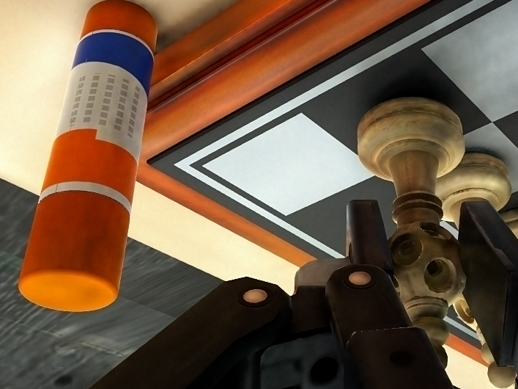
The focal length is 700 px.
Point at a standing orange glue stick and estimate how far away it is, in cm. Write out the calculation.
Location: (113, 105)
Edge pixels: (63, 99), (146, 111)
Size in the image = √((146 - 63)² + (111 - 99)²) = 84 px
Actual size ≈ 1.9 cm
Distance = focal length × actual size / size in the image = 700 × 1.9 / 84 = 15.8 cm
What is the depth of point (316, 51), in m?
0.180
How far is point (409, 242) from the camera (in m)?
0.165
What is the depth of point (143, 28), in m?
0.186
